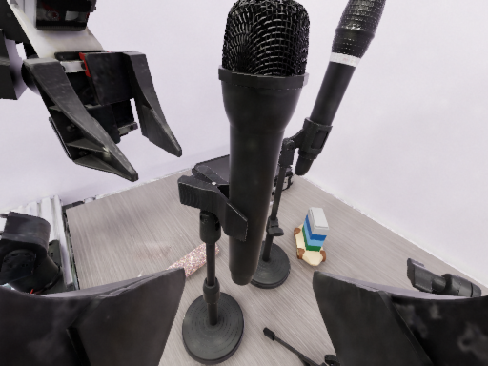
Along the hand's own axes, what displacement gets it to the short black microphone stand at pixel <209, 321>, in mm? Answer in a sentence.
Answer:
Go 61 millimetres left, 272 millimetres down and 134 millimetres forward.
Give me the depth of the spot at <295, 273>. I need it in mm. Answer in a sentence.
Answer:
It's about 466 millimetres away.
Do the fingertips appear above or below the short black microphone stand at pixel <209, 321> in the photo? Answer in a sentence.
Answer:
The fingertips appear above the short black microphone stand at pixel <209, 321> in the photo.
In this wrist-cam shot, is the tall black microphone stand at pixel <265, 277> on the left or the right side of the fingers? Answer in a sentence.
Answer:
I'd say right.
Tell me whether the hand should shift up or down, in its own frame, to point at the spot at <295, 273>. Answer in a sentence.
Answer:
To aim directly at the spot at <295, 273>, the end effector must shift, in its own frame, down.
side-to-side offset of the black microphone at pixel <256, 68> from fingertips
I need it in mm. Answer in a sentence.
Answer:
It's 4 millimetres right.
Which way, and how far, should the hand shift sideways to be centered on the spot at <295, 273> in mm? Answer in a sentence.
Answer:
That's 115 millimetres right.
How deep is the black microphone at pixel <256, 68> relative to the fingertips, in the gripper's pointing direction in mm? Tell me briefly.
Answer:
Approximately 25 millimetres.
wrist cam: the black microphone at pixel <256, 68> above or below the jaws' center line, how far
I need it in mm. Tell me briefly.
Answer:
Should be 97 millimetres up.
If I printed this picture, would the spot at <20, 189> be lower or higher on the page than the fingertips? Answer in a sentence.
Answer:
In the picture, the spot at <20, 189> appears higher than the fingertips.
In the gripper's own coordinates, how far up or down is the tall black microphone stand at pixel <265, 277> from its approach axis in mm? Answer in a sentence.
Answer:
Go 273 millimetres down.
